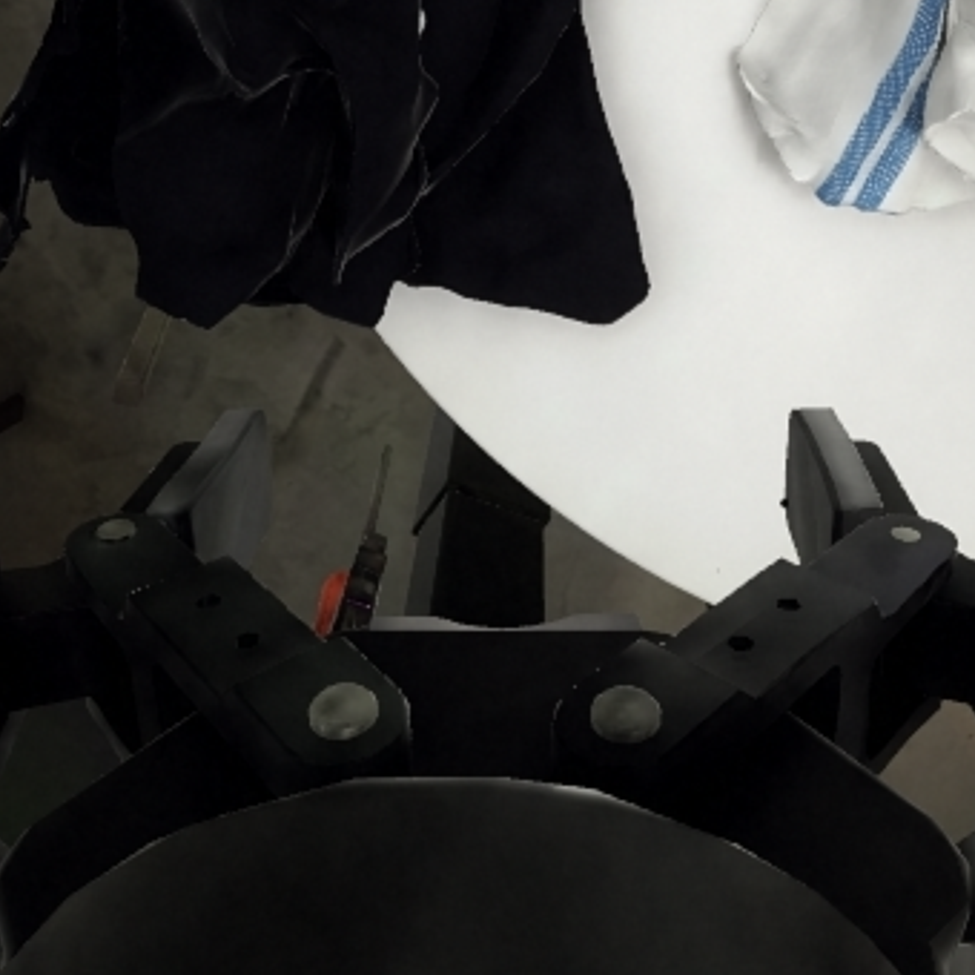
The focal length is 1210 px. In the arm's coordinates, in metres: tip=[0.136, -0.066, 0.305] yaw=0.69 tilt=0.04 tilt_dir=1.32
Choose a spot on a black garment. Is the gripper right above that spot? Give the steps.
Black garment: at (394, 81)
Going straight down, the gripper lands at: (540, 118)
Error right in the picture ≈ -0.051 m
Error up in the picture ≈ 0.025 m
Picture right, in the arm's axes = (cos(yaw), sin(yaw)) = (cos(0.69), sin(0.69)) = (0.771, 0.637)
Picture up, in the arm's axes = (-sin(yaw), cos(yaw)) = (-0.637, 0.771)
Move = error right * picture right + error up * picture up = -0.051 * (0.771, 0.637) + 0.025 * (-0.637, 0.771) = (-0.055, -0.013) m
Goal = tip + move = (0.136, -0.066) + (-0.055, -0.013) = (0.081, -0.079) m
Distance to move = sqrt((-0.055)^2 + (-0.013)^2) = 0.057 m
Lined up (within 0.02 m)? 0.057 >= 0.02, so no
